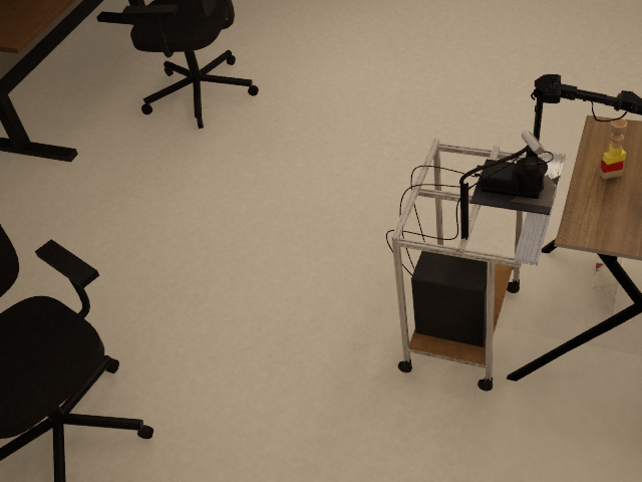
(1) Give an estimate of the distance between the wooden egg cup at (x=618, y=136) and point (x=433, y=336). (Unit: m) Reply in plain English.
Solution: About 0.94 metres apart.
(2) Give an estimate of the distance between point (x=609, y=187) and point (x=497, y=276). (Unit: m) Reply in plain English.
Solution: About 0.65 metres apart.
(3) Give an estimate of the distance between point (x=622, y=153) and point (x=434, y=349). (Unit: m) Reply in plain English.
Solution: About 0.92 metres apart.
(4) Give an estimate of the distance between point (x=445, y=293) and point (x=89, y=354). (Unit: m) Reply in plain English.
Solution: About 1.20 metres apart.
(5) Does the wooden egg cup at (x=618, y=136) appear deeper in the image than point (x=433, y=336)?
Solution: No.
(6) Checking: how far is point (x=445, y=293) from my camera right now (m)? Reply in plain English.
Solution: Approximately 2.74 metres.
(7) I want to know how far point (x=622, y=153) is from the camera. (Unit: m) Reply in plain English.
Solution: Close to 2.55 metres.
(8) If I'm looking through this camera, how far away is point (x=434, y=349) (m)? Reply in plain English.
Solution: Estimated at 2.90 metres.
